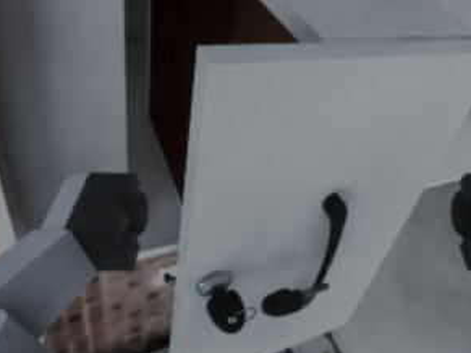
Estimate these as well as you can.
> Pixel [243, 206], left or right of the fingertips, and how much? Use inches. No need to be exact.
Left 1 inch.
